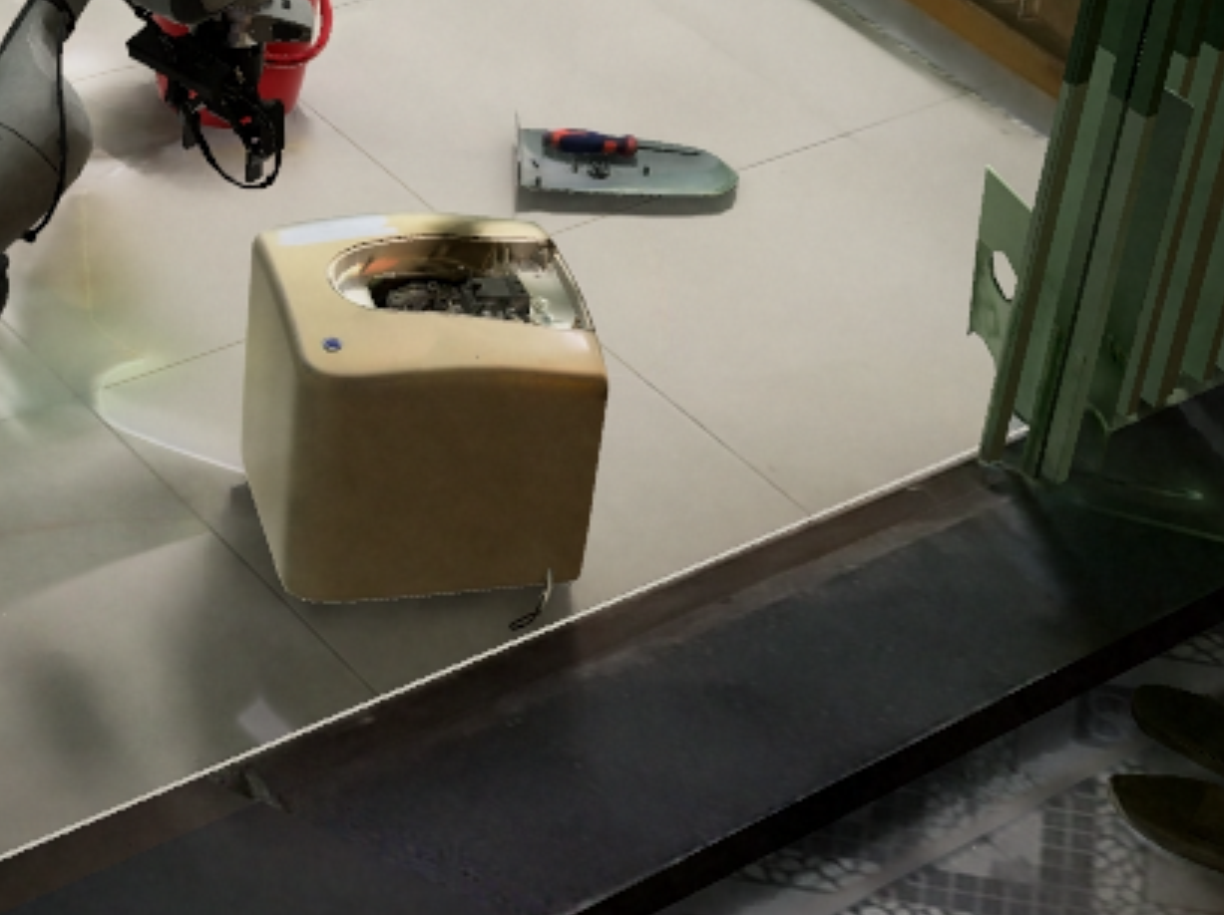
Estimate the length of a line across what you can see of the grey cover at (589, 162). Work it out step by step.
Physical size ≈ 28.1 cm
Edge pixels: (517, 147), (724, 192)
Apparent size = sqrt((724 - 517)^2 + (192 - 147)^2) = 212 px
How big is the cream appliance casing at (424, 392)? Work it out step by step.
Physical size ≈ 42.1 cm
Edge pixels: (412, 597), (436, 212)
Apparent size = sqrt((436 - 412)^2 + (597 - 212)^2) = 386 px
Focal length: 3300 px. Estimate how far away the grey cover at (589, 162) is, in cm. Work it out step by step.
Depth = focal length * physical size / apparent size = 3300 * 28.1 / 212 = 437.4 cm
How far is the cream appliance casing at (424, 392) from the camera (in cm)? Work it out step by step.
Depth = focal length * physical size / apparent size = 3300 * 42.1 / 386 = 359.9 cm
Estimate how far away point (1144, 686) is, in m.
3.69
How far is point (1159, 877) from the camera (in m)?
3.47
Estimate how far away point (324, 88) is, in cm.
444.7
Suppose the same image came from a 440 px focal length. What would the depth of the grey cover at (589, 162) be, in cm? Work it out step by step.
Depth = focal length * physical size / apparent size = 440 * 28.1 / 212 = 58.3 cm
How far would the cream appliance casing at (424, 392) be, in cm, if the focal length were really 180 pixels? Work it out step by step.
Depth = focal length * physical size / apparent size = 180 * 42.1 / 386 = 19.6 cm
